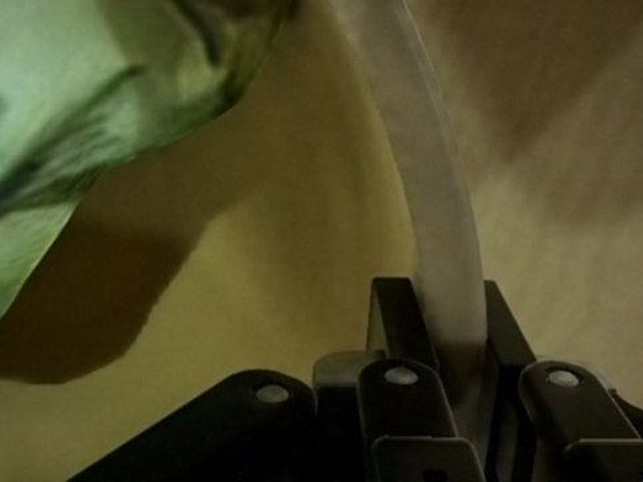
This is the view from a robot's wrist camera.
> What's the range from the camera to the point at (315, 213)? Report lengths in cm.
It's about 23.3 centimetres away.
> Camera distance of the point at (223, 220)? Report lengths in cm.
Maybe 26.3 centimetres.
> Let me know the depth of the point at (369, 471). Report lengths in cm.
Estimated at 11.0 centimetres.
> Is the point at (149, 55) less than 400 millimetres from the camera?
yes
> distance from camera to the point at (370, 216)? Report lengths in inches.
Roughly 8.1 inches.
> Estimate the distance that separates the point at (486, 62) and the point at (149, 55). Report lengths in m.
About 0.122 metres.
